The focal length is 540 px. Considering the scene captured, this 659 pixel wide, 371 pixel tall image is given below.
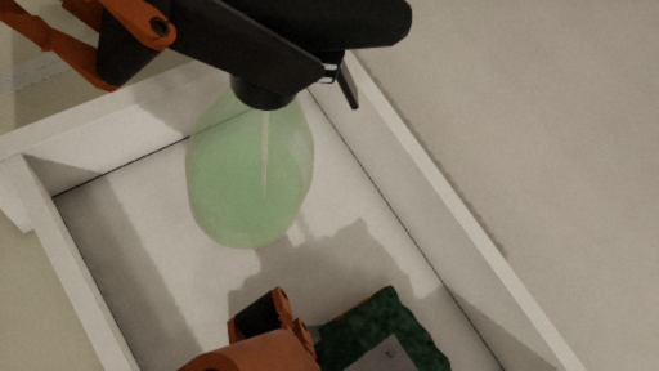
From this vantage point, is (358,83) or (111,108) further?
(358,83)

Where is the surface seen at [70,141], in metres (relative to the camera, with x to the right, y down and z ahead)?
(-0.151, -0.026, 0.316)

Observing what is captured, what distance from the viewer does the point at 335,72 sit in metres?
0.224

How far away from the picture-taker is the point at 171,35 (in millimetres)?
150

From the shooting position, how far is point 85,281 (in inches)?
10.99

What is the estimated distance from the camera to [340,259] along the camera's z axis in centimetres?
38.0

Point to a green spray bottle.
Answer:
(229, 161)

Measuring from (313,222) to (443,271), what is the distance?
0.319ft

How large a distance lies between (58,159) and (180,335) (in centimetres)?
13.0

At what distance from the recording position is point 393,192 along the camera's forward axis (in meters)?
0.391

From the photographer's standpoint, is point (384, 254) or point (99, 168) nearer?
point (99, 168)

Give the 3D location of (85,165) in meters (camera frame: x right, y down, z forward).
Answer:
(-0.156, -0.013, 0.348)

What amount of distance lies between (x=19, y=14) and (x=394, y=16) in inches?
4.83

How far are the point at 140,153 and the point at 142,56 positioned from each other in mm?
240

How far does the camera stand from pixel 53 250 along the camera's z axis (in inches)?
11.10

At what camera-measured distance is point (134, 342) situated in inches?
13.08

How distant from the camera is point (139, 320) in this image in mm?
338

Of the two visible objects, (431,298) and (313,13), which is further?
(431,298)
